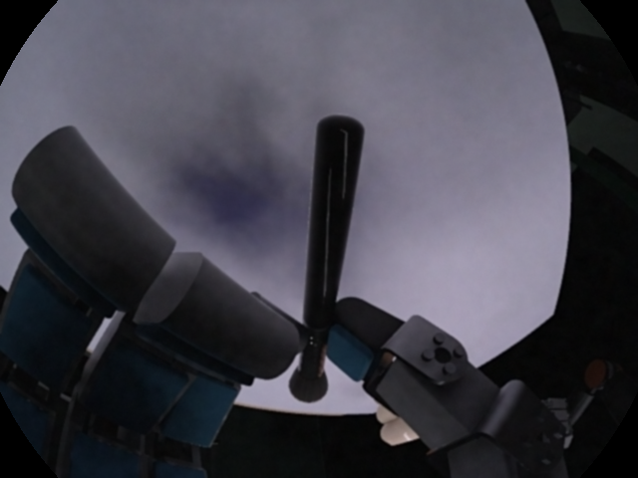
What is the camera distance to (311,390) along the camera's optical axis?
0.114 metres

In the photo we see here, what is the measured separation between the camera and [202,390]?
70 mm

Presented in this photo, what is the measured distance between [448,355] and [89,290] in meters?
0.088

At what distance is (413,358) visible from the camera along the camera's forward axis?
0.061m

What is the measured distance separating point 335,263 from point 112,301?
0.055 m

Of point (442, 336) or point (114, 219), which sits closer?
point (114, 219)

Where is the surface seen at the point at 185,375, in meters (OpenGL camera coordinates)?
(-0.036, -0.037, -0.052)

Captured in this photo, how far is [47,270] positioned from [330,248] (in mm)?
73

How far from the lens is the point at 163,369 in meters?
0.048

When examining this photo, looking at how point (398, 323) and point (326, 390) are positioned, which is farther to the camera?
point (326, 390)

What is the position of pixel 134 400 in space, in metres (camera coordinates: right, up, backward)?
(-0.051, -0.044, -0.042)

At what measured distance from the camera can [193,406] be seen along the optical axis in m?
0.066

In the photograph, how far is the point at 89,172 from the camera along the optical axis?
0.020 m

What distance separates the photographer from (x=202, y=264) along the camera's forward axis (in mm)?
33

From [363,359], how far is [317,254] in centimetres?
3.8

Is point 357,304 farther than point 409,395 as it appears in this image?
Yes

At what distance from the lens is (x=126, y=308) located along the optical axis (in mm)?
24

